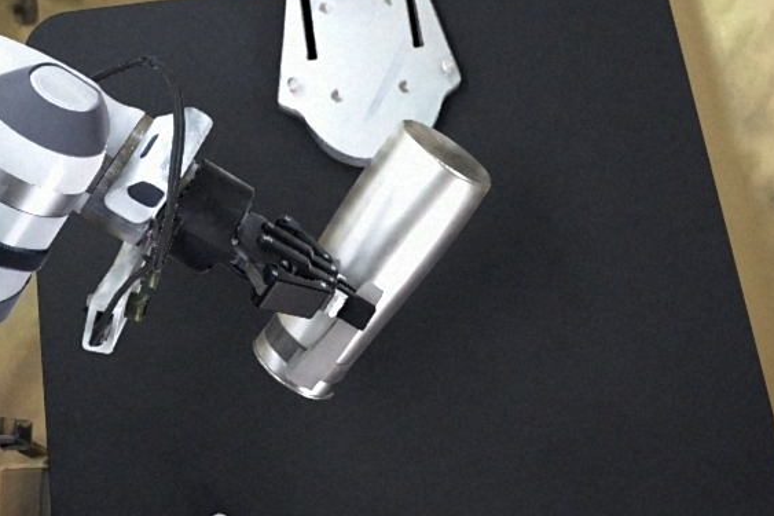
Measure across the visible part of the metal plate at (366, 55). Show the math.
Actual size ≈ 17.1 cm
Opposite edges: (280, 62), (432, 3)
Apparent size = √((432 − 280)² + (62 − 3)²) = 163 px
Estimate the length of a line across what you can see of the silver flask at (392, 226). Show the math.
Actual size ≈ 24.3 cm
Opposite edges: (279, 382), (454, 141)
Apparent size = √((454 − 279)² + (382 − 141)²) = 298 px
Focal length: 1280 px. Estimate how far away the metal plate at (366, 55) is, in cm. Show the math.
Distance from the camera = focal length × actual size ÷ apparent size = 1280 × 17.1 ÷ 163 = 134.3 cm
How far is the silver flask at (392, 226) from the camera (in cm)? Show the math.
Distance from the camera = focal length × actual size ÷ apparent size = 1280 × 24.3 ÷ 298 = 104.4 cm
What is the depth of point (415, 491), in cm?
119.7
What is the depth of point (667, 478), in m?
1.226
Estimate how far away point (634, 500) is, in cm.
121.6
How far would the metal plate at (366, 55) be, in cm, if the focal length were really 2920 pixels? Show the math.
Distance from the camera = focal length × actual size ÷ apparent size = 2920 × 17.1 ÷ 163 = 306.3 cm
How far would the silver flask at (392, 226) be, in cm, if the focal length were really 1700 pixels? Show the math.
Distance from the camera = focal length × actual size ÷ apparent size = 1700 × 24.3 ÷ 298 = 138.6 cm
